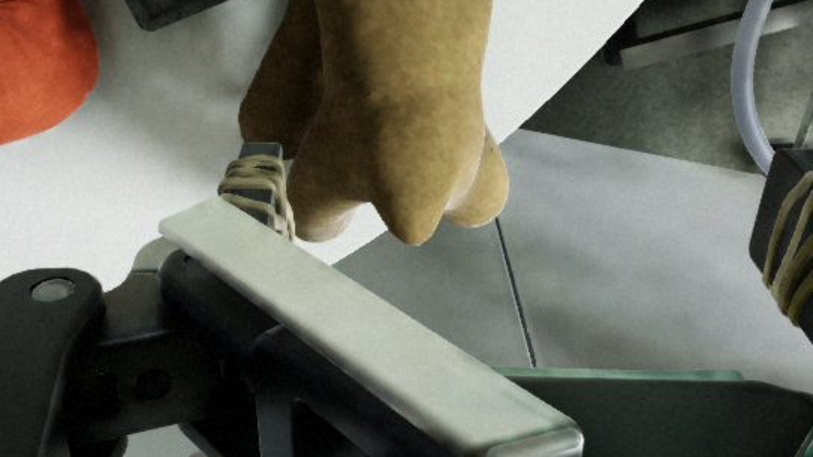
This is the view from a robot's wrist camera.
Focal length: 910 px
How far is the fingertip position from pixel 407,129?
0.072 m
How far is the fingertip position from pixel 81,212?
0.240 m
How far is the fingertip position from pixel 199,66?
0.191 m
